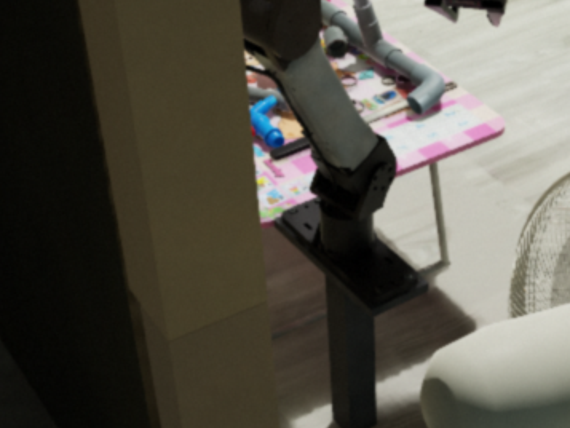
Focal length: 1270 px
I need the actual distance from the gray pipe assembly at (366, 24) to the surface at (383, 152), not the on-screen one. Report lengths in cm. No need to be exact. Reply in plain English.

Between the gray pipe assembly at (366, 24) and the surface at (383, 152), the distance is 44 cm.

How far off is the blue tap at (262, 123) from whoever took this picture? Report lengths in cm. No need to be exact. Reply in plain English.

The depth at the blue tap at (262, 123) is 170 cm.

how far away is the surface at (455, 348) from the surface at (112, 344)
Report lengths in cm. No need to be exact. Reply in plain English.

The segment joining the surface at (112, 344) and the surface at (455, 348) has a length of 38 cm.

Which one is more in the foreground, the gray pipe assembly at (366, 24) or the surface at (455, 348)? Reply in plain English.

In the depth comparison of the gray pipe assembly at (366, 24) and the surface at (455, 348), the closer one is the surface at (455, 348).

How far does the camera sit from the surface at (380, 297)? Report lengths in cm. No need to be exact. Reply in plain English.

From the lens, the surface at (380, 297) is about 143 cm away.

Judging from the image, how far is the surface at (380, 297) from the blue tap at (262, 123)? Report lengths in cm. No need to be exact. Reply in plain English.

The estimated distance from the blue tap at (262, 123) to the surface at (380, 297) is 37 cm.

How much distance lies between the surface at (285, 126) and the surface at (277, 77), point to point? Report lengths in cm. No need to be exact. Reply in plain English.

The segment joining the surface at (285, 126) and the surface at (277, 77) has a length of 44 cm.

